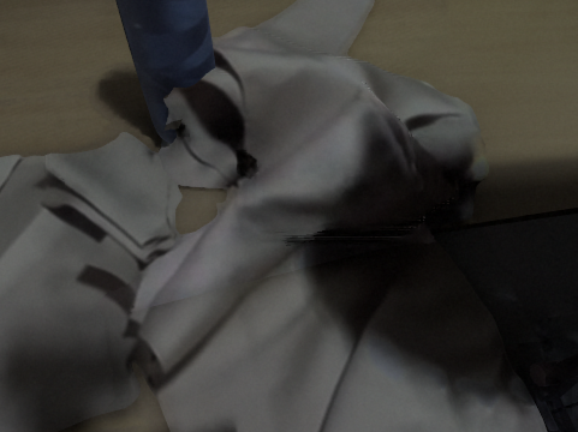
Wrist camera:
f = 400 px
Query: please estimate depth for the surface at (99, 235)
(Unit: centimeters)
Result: Close to 19.6 cm.
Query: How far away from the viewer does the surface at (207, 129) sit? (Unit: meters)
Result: About 0.213 m.
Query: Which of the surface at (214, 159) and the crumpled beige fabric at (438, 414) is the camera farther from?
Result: Looks like the surface at (214, 159).
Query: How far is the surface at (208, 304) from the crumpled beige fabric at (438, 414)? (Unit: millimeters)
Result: approx 108 mm
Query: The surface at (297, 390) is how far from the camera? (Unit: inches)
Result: I'd estimate 6.3 in.
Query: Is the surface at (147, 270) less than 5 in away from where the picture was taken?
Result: No.
